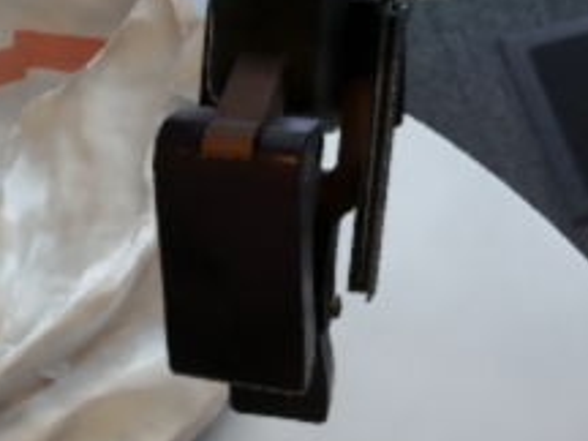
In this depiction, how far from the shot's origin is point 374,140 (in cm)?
35.4

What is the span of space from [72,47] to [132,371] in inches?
9.21

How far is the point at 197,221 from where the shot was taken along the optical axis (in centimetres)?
32.0

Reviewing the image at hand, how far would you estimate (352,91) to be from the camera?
352mm

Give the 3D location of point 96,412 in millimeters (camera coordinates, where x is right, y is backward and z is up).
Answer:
(-88, -802, -86)

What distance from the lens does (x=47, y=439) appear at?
0.795 m

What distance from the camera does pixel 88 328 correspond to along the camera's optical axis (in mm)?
802

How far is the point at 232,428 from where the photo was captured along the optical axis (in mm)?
857

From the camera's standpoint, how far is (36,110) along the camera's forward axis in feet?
3.013

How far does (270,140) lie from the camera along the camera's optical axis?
12.28 inches

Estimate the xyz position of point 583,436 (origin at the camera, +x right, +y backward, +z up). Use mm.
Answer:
(132, -842, -100)

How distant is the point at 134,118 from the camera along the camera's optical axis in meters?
0.902

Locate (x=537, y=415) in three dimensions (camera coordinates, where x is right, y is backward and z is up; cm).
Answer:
(11.3, -85.0, -9.1)
